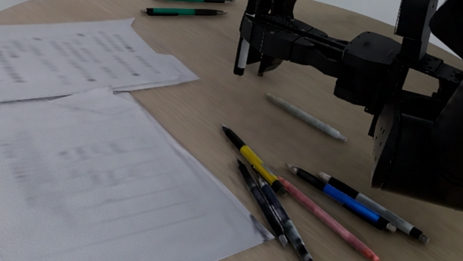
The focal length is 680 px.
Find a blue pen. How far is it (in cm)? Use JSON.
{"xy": [350, 203], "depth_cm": 74.5}
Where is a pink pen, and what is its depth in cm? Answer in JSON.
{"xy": [373, 257], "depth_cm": 67.8}
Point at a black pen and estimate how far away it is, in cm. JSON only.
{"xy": [261, 199], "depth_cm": 72.2}
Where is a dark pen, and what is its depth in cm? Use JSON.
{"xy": [282, 213], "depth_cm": 70.6}
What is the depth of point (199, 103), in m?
0.891
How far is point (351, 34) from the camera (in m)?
1.178
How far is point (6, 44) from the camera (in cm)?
93.2
